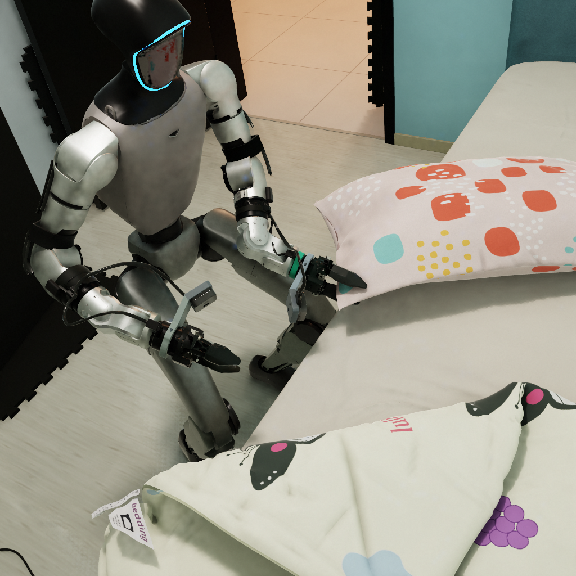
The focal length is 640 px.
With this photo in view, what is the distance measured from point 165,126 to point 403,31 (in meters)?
1.500

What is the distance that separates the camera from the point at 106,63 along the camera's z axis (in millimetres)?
2297

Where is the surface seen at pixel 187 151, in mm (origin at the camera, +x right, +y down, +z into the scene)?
(-177, -242, 1129)

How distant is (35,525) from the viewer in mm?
1527

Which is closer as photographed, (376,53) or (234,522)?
(234,522)

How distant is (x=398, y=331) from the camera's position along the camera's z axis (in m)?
1.214

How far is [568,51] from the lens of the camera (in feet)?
6.377

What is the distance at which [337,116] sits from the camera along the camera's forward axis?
282.0cm

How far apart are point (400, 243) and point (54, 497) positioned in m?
1.063

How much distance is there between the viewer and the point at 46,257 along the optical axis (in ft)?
3.443

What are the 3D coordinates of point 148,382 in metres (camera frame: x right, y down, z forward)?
(-0.395, 0.267, 1.817)

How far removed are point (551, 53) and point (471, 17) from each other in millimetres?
305

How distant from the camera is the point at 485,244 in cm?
117.1

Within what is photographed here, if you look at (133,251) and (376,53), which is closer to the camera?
(133,251)

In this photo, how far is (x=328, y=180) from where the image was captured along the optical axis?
2.459 metres

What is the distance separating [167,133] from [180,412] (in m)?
0.889

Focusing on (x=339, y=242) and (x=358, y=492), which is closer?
(x=358, y=492)
